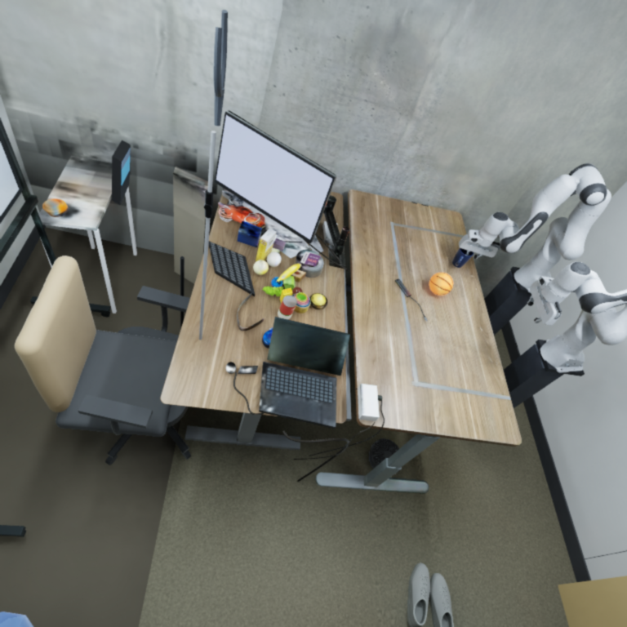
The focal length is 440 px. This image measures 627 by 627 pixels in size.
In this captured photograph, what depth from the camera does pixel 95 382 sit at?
192.5 centimetres

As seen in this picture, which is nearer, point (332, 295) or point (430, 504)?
point (332, 295)

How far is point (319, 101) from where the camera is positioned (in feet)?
7.252

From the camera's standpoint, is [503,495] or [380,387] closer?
[380,387]

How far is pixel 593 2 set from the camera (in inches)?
72.60

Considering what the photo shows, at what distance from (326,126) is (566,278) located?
140.0 centimetres

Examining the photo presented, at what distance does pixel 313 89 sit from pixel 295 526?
2.222 metres

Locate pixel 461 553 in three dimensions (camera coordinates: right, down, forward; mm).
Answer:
(810, 1315, 2382)

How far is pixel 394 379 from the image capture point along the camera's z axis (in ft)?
6.198

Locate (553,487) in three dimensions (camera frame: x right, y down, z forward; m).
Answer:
(1.491, 1.081, 2.702)

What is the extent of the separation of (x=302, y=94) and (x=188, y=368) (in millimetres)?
1460

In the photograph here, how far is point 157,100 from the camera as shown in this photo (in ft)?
7.315

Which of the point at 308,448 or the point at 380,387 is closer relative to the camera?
the point at 380,387

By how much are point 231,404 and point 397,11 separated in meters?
1.812

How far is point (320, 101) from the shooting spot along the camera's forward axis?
2.210 m

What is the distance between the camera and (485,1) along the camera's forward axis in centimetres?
185.1

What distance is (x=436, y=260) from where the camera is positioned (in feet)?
7.915
